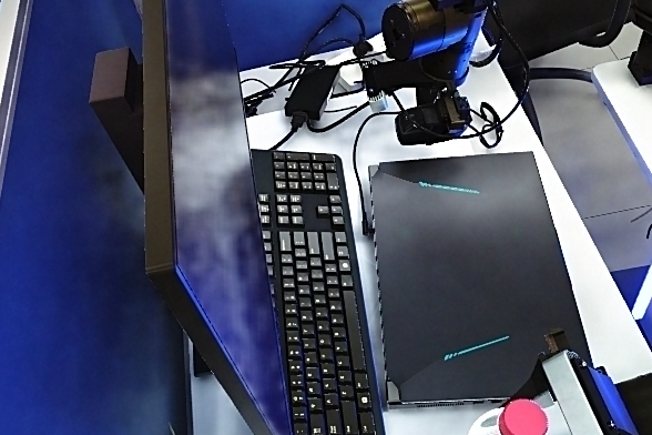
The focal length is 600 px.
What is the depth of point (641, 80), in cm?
99.4
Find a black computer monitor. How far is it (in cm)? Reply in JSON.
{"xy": [223, 305], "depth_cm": 34.3}
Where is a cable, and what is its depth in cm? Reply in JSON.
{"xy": [322, 27], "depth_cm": 107.8}
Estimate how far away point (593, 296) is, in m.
0.80
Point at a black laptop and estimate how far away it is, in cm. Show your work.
Position in the image: (469, 251)
Endpoints: (378, 287), (568, 272)
Span in the image = √((568 − 378)² + (287 − 272)²) = 191 px
Real span ≈ 23.5 cm
Depth = focal length × real span ÷ span in the image = 600 × 23.5 ÷ 191 = 73.8 cm
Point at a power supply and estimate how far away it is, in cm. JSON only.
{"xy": [316, 90], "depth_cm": 97.6}
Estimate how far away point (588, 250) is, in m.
0.84
